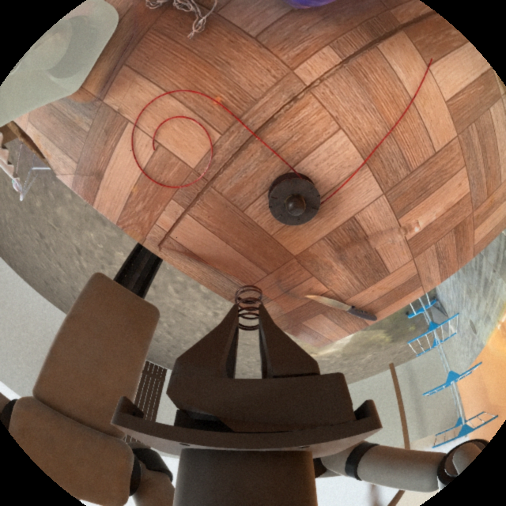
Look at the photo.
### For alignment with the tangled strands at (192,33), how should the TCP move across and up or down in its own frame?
54 mm left and 239 mm up.

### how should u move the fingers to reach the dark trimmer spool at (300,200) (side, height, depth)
50 mm right, 61 mm up and 88 mm forward.

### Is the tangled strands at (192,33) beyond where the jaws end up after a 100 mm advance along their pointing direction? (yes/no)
No.

